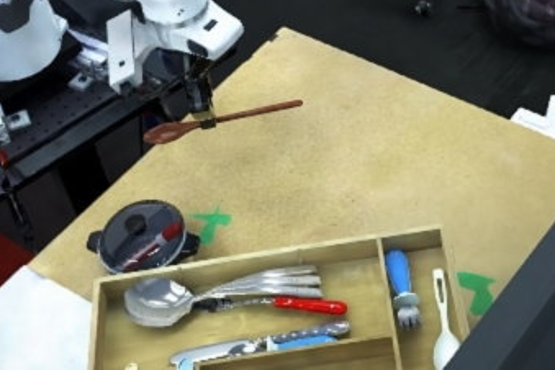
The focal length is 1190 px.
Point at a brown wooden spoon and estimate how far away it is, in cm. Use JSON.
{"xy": [177, 133], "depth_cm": 169.8}
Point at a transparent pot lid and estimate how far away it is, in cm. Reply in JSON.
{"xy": [146, 236], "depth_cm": 161.6}
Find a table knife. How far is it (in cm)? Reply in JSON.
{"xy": [223, 351], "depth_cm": 140.6}
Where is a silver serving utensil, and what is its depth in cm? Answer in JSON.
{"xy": [302, 282], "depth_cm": 145.8}
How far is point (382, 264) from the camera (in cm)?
142.8
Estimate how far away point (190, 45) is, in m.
1.534
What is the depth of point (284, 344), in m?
1.385
